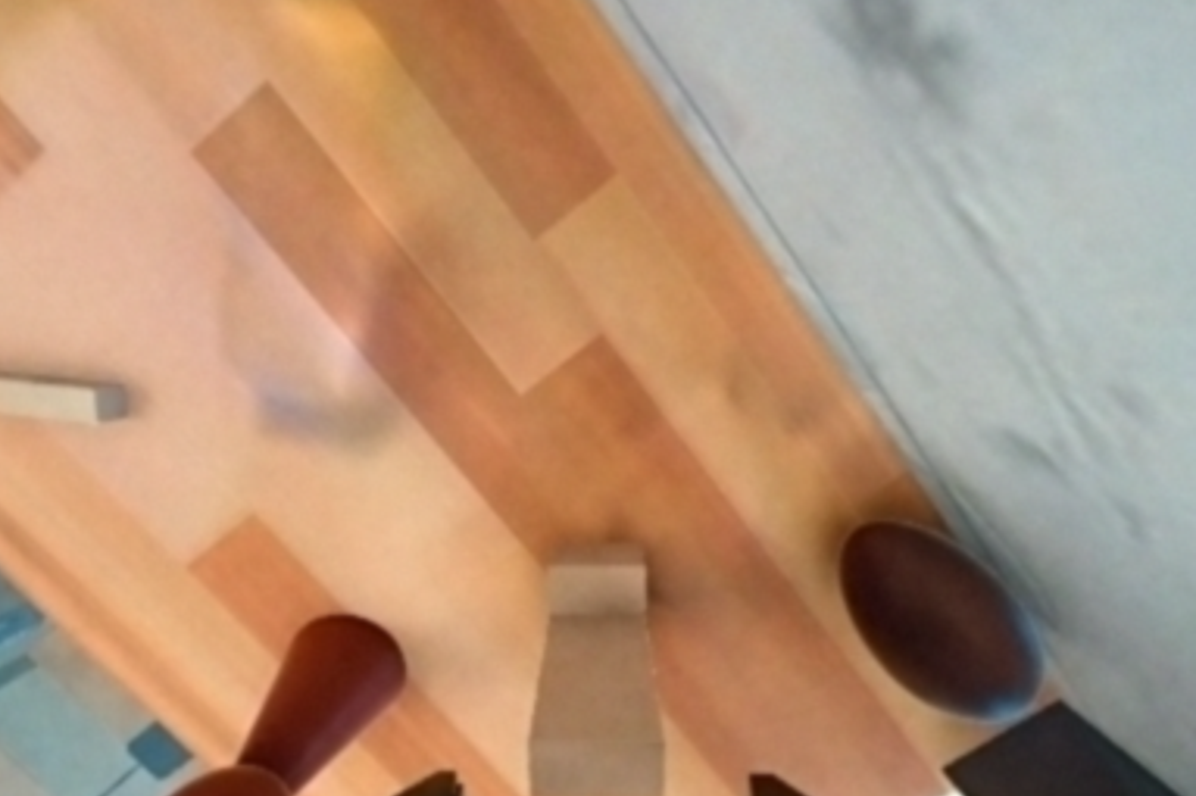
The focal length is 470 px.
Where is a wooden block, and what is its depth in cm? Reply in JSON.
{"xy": [604, 666], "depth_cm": 11.5}
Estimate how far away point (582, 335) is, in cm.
13.7
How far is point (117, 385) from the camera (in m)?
0.14
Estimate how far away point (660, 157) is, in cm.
12.8
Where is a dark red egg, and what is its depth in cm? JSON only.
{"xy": [900, 619], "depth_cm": 11.6}
